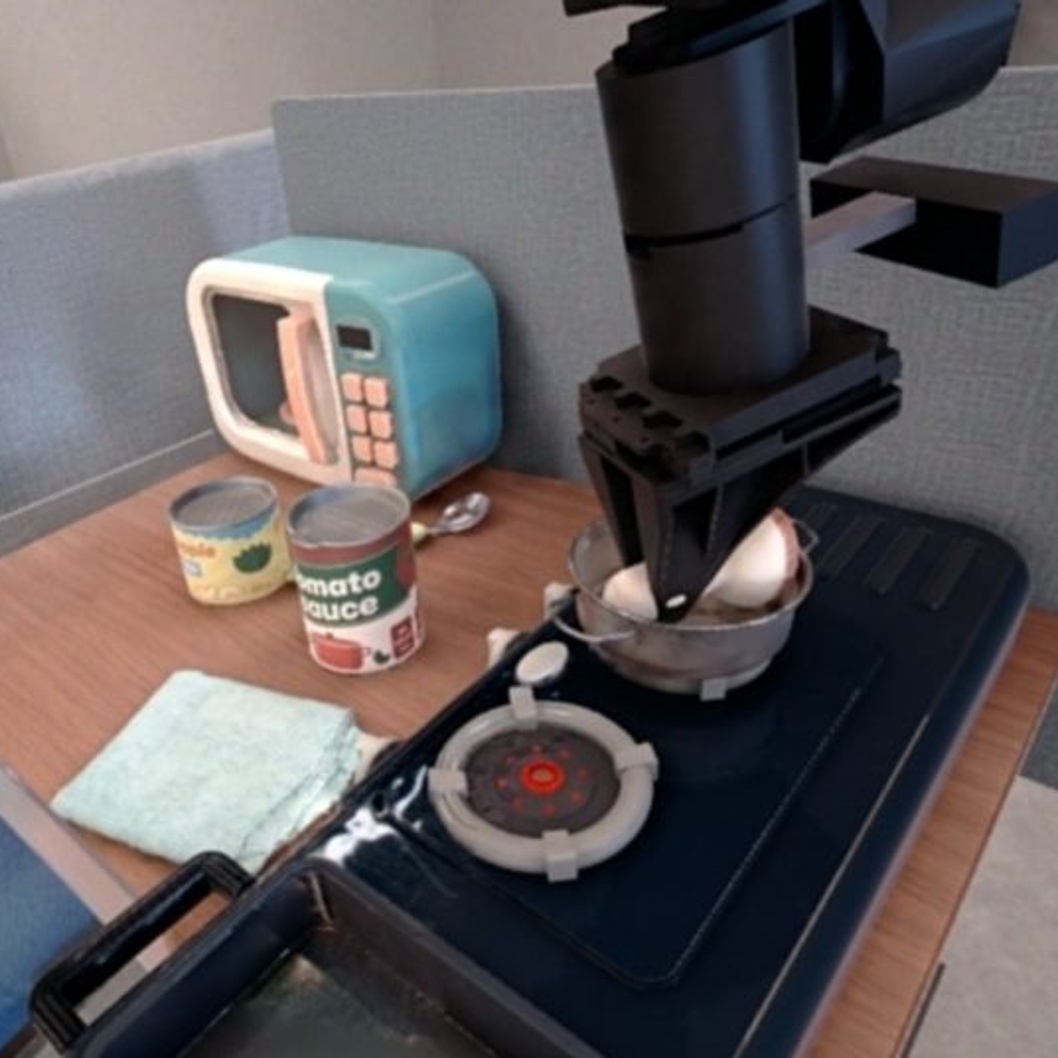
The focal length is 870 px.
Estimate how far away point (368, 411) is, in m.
0.580
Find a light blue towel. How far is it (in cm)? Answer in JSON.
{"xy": [182, 788], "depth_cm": 39.5}
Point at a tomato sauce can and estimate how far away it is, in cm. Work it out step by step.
Pixel: (342, 608)
Endpoints: (341, 483), (379, 672)
Apparent size = √((379 − 341)² + (672 − 483)²) = 193 px
True size ≈ 10.5 cm
Depth = focal length × true size ÷ apparent size = 870 × 10.5 ÷ 193 = 47.3 cm
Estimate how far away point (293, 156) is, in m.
0.678
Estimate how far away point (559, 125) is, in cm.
51.9
